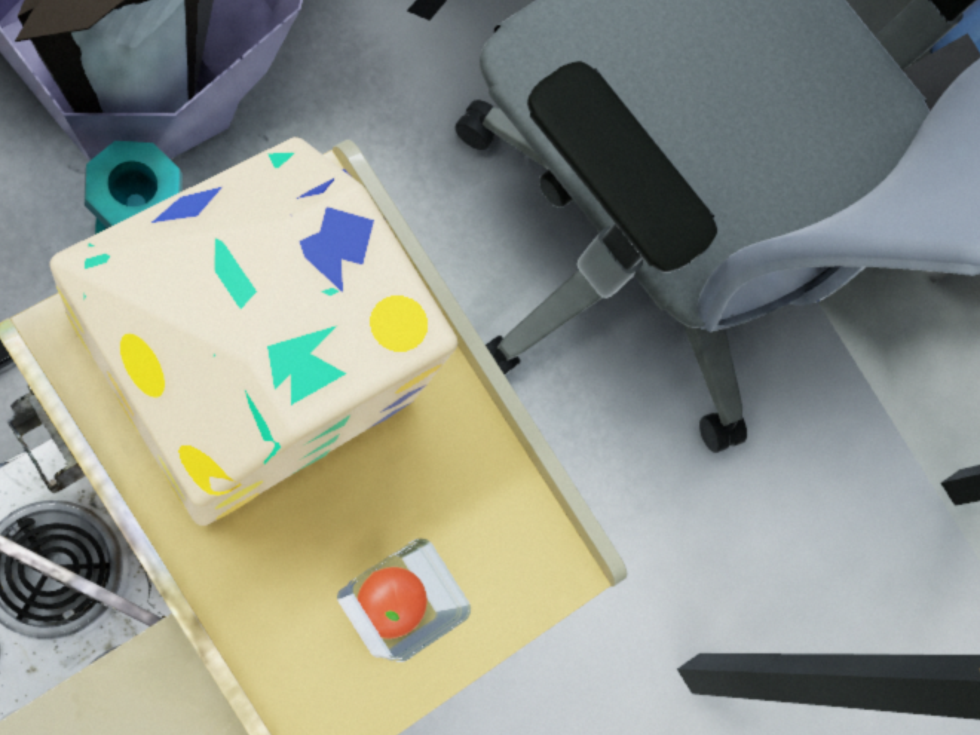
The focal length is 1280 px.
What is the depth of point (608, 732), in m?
1.942
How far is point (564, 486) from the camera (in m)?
0.928
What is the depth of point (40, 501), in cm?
126.6
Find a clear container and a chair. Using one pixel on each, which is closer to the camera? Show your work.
Clear container: at (449, 599), depth ≈ 83.9 cm
Chair: at (649, 101), depth ≈ 162.0 cm
Comparison: 83.9 < 162.0
Closer: clear container
